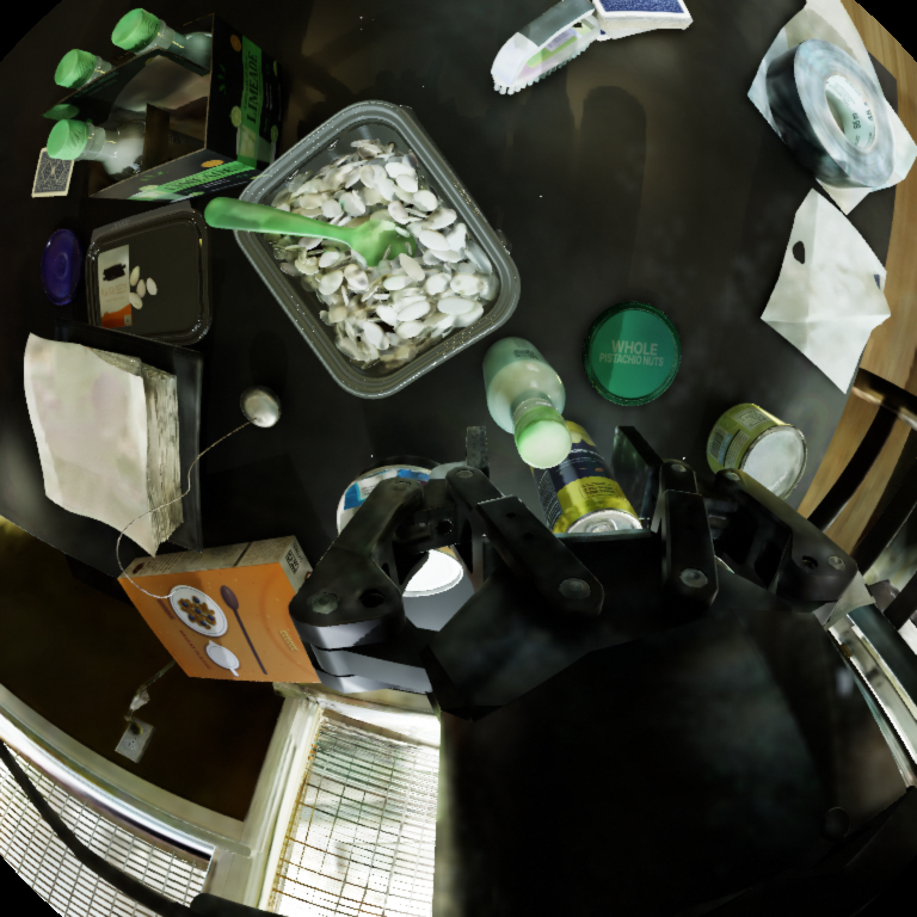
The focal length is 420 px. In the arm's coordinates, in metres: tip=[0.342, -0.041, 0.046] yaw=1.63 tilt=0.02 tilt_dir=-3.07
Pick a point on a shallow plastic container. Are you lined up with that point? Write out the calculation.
Shallow plastic container: at (182, 318)
Spot straight below the gripper: (545, 433)
Error right in the image ~ -0.297 m
Error up in the image ~ 0.063 m
Image right, in the arm's axes = (cos(yaw), sin(yaw)) = (cos(1.63), sin(1.63)) = (-0.059, 0.998)
Image up, in the arm's axes = (-sin(yaw), cos(yaw)) = (-0.998, -0.059)
Move = error right * image right + error up * image up = -0.297 * (-0.059, 0.998) + 0.063 * (-0.998, -0.059) = (-0.045, -0.300) m
New position = tip + move = (0.342, -0.041) + (-0.045, -0.300) = (0.297, -0.341) m
Length of the move = sqrt((-0.045)**2 + (-0.300)**2) = 0.303 m
Lined up (within 0.02 m)? 0.303 >= 0.02, so no
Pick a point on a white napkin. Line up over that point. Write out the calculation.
White napkin: at (836, 262)
Spot straight below the gripper: (545, 433)
Error right in the image ~ 0.341 m
Error up in the image ~ 0.120 m
Image right, in the arm's axes = (cos(yaw), sin(yaw)) = (cos(1.63), sin(1.63)) = (-0.059, 0.998)
Image up, in the arm's axes = (-sin(yaw), cos(yaw)) = (-0.998, -0.059)
Move = error right * image right + error up * image up = 0.341 * (-0.059, 0.998) + 0.120 * (-0.998, -0.059) = (-0.140, 0.333) m
New position = tip + move = (0.342, -0.041) + (-0.140, 0.333) = (0.202, 0.292) m
Length of the move = sqrt((-0.140)**2 + 0.333**2) = 0.361 m
Lined up before the move (within 0.02 m)? 0.361 >= 0.02, so no
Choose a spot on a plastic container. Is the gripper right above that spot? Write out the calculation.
Plastic container: at (308, 302)
Spot straight below the gripper: (545, 433)
Error right in the image ~ -0.145 m
Error up in the image ~ 0.059 m
Image right, in the arm's axes = (cos(yaw), sin(yaw)) = (cos(1.63), sin(1.63)) = (-0.059, 0.998)
Image up, in the arm's axes = (-sin(yaw), cos(yaw)) = (-0.998, -0.059)
Move = error right * image right + error up * image up = -0.145 * (-0.059, 0.998) + 0.059 * (-0.998, -0.059) = (-0.050, -0.148) m
New position = tip + move = (0.342, -0.041) + (-0.050, -0.148) = (0.292, -0.189) m
Length of the move = sqrt((-0.050)**2 + (-0.148)**2) = 0.156 m
Lined up (within 0.02 m)? 0.156 >= 0.02, so no
